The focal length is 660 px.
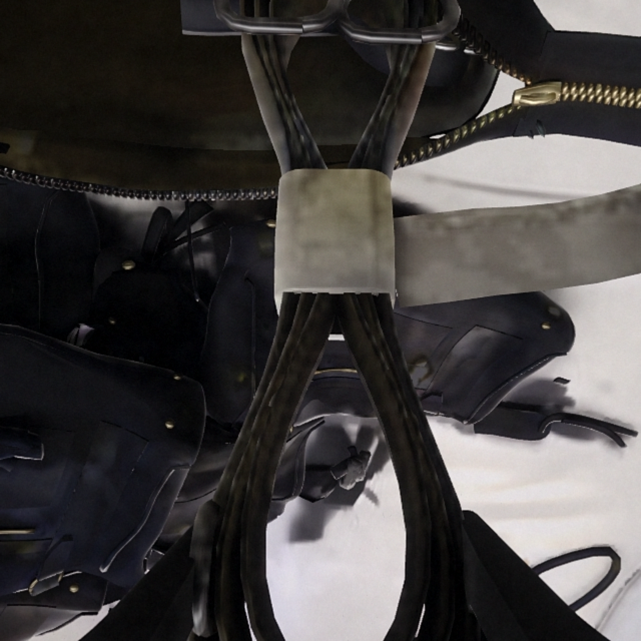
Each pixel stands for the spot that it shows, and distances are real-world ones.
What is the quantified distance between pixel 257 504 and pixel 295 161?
6.4 centimetres

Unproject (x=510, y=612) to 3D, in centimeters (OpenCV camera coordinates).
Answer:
(2.2, 3.3, 7.5)

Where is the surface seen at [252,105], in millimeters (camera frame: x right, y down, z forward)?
(-33, -104, 319)

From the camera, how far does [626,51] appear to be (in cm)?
23.6

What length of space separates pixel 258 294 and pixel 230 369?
6.5cm

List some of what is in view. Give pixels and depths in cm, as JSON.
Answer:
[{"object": "folded black shoulder strap", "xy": [337, 296], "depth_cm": 12.2}]

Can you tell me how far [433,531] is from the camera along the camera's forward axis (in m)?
0.10

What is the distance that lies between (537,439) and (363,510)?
0.892 feet

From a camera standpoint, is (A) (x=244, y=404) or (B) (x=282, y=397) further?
(A) (x=244, y=404)

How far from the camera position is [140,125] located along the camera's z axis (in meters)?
0.31

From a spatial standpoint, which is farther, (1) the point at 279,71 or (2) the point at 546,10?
(2) the point at 546,10

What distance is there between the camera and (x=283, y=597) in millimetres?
1074

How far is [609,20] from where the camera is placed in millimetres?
427

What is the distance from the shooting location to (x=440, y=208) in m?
0.53

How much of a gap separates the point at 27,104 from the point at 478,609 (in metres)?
0.30

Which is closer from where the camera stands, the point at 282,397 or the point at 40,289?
the point at 282,397

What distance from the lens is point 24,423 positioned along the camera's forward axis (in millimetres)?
455

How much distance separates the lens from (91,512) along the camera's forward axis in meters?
0.52
